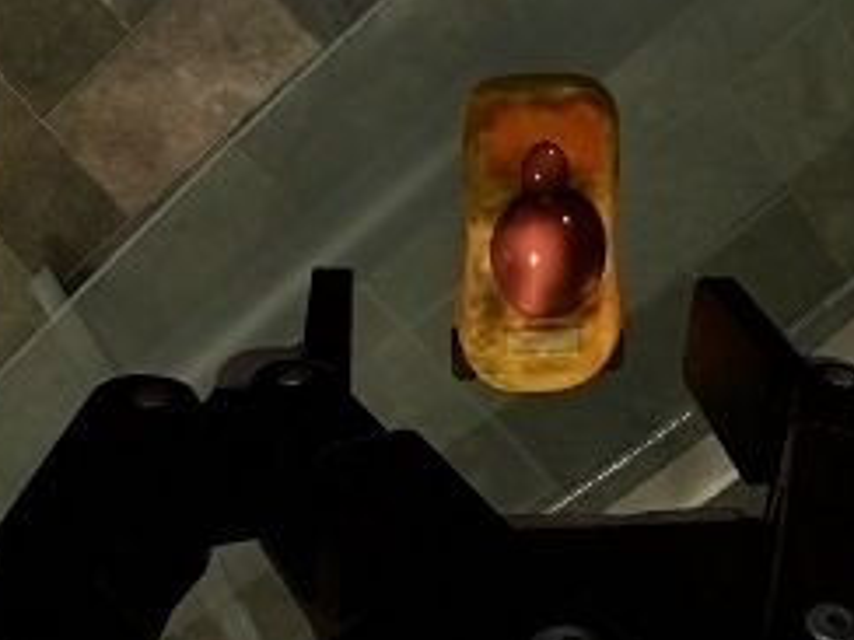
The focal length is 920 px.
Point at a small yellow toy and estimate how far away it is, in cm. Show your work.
Position in the image: (544, 288)
Opposite edges: (465, 232), (616, 232)
Apparent size = 616 − 465 = 151 px
Actual size ≈ 3.4 cm
Depth = focal length × actual size / apparent size = 920 × 3.4 / 151 = 20.7 cm
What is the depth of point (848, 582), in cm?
7.6
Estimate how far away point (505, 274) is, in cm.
19.8
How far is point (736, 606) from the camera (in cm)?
8.1
